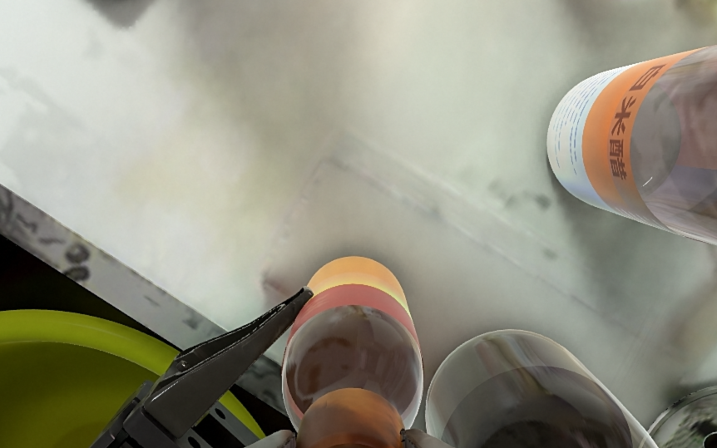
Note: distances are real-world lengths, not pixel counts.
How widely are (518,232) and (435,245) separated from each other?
0.044 meters

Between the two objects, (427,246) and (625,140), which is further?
(427,246)

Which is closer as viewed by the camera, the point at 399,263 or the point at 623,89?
the point at 623,89

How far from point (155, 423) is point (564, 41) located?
0.840 feet

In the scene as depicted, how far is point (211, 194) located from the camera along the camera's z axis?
317mm

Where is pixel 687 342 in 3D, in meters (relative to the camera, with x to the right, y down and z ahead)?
(0.177, 0.063, 0.330)

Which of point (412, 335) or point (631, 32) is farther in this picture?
point (631, 32)

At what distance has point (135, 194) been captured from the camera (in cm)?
31.6

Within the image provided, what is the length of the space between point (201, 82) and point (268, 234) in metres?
0.084

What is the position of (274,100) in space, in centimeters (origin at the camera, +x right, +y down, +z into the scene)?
(-4.3, -6.2, 31.0)

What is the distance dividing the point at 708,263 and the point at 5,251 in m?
0.495

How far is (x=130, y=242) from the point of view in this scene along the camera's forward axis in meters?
0.320

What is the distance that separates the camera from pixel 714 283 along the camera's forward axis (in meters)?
0.325

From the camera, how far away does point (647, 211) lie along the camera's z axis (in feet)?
0.716

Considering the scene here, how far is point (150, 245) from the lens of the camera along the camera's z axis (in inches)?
12.62

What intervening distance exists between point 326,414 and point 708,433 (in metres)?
0.233

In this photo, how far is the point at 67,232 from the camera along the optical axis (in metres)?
0.317

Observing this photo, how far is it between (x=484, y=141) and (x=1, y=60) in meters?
0.247

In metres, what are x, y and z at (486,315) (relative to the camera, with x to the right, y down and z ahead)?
(0.068, 0.049, 0.327)

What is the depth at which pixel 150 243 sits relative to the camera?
32.0cm

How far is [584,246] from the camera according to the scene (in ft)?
1.056
